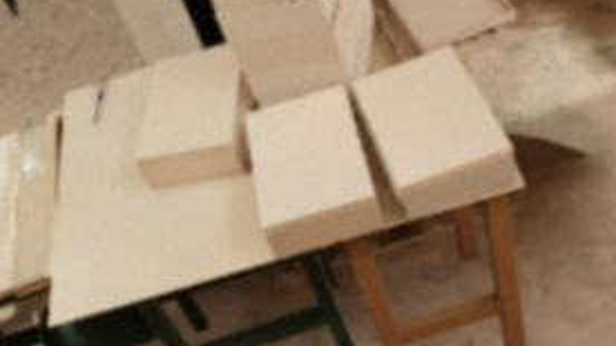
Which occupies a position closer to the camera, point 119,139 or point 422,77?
point 422,77

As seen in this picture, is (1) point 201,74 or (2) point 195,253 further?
(1) point 201,74

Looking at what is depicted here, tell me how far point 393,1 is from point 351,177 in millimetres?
655

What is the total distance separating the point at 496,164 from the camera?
5.398 feet

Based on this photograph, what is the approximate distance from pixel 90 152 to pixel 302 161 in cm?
65.8

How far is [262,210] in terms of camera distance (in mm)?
1681

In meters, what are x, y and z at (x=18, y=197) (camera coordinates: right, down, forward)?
(-0.727, 0.062, 2.103)

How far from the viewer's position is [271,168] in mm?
1759

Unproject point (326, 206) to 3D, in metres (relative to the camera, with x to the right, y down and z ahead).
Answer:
(0.037, 0.066, 1.643)

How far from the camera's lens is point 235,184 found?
6.254ft

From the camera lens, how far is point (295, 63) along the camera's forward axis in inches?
73.49

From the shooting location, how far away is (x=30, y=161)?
2192 millimetres

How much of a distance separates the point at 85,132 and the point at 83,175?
0.161 metres

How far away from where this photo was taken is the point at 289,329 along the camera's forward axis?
2.331 meters

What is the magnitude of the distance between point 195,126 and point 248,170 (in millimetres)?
158

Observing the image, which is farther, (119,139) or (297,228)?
(119,139)

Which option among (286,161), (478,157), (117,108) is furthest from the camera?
(117,108)

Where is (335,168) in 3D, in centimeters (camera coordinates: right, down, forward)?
(5.7, -0.9, 170.9)

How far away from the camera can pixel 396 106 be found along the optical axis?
70.46 inches

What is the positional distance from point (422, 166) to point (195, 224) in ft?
1.745

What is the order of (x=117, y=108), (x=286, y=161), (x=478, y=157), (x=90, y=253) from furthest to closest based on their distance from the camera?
1. (x=117, y=108)
2. (x=90, y=253)
3. (x=286, y=161)
4. (x=478, y=157)

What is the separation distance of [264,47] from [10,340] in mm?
1355

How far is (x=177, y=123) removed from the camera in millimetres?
1943
